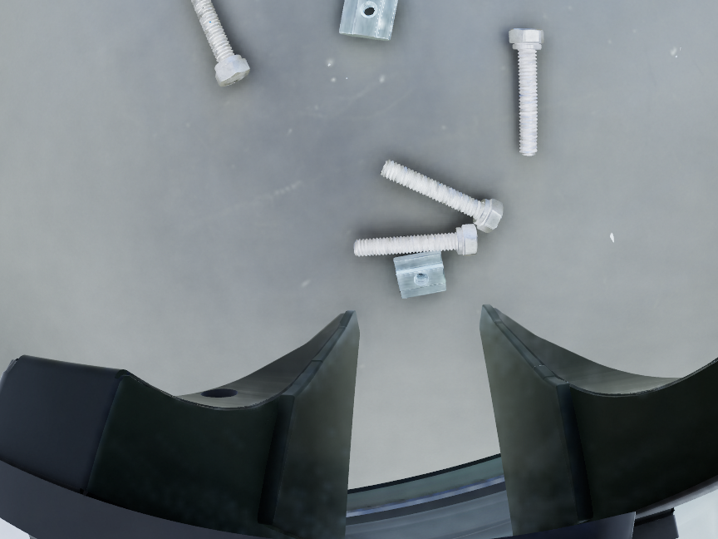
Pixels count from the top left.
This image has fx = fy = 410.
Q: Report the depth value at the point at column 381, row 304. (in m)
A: 0.187 meters
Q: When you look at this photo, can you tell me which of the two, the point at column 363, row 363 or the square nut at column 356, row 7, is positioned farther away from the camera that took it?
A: the point at column 363, row 363
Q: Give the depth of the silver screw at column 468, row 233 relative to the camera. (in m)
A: 0.158 meters
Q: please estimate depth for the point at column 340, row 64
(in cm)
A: 14.2 centimeters
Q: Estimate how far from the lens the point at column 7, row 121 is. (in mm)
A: 156 millimeters
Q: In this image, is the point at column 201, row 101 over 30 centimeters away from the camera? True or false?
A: false
